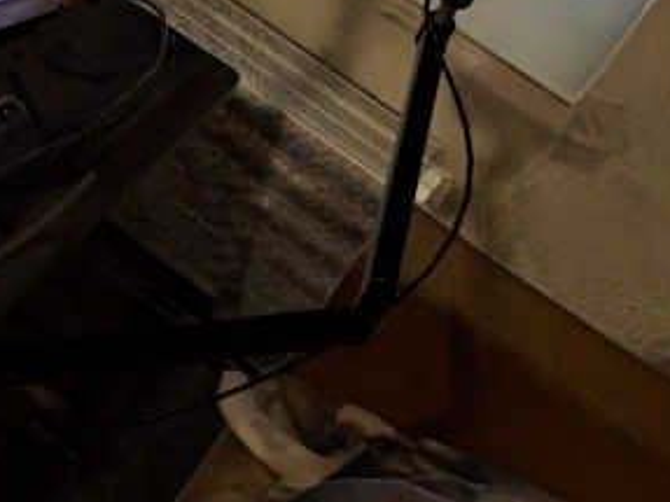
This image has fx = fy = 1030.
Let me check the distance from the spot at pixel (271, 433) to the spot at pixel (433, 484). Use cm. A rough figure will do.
approx. 21 cm
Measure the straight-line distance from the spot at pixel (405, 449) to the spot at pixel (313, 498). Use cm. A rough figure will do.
approx. 15 cm
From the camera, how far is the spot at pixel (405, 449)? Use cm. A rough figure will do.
approx. 124 cm
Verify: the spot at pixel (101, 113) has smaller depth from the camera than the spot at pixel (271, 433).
yes
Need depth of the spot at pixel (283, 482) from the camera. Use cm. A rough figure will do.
approx. 121 cm
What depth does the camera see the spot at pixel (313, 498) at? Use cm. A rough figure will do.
approx. 114 cm
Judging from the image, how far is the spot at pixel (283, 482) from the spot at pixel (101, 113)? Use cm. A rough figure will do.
approx. 48 cm
